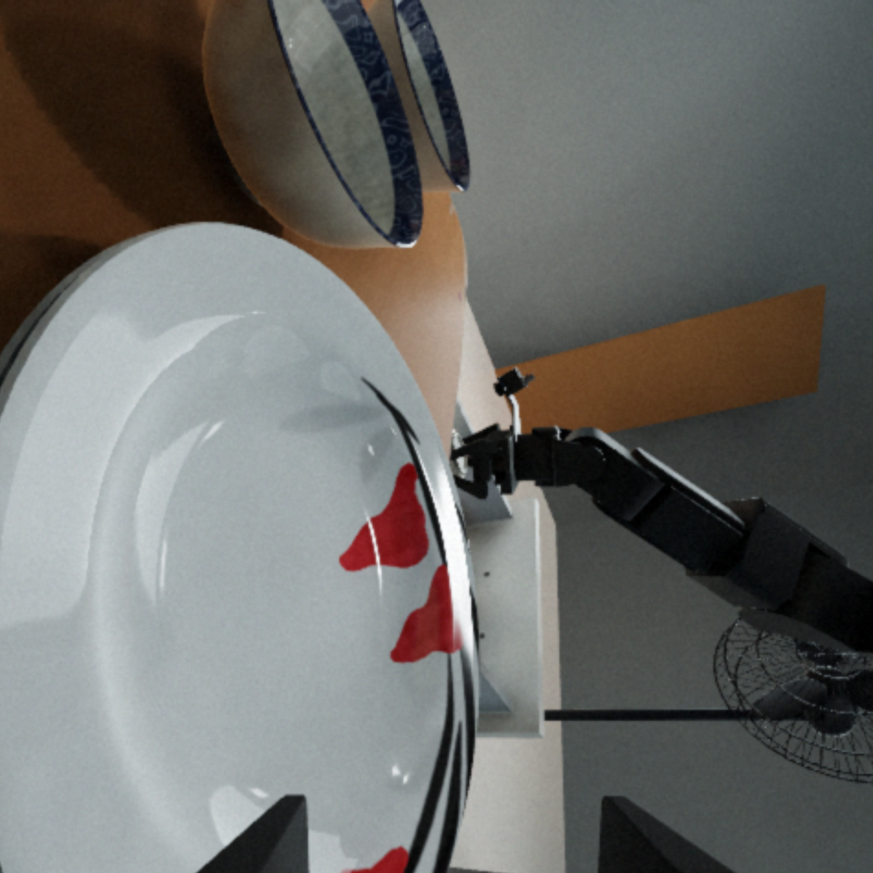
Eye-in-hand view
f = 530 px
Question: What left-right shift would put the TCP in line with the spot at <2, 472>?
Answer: left: 0.070 meters

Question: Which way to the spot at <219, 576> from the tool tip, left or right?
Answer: left

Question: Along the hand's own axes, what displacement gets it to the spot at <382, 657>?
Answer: left: 0.021 meters; down: 0.053 meters; forward: 0.151 meters

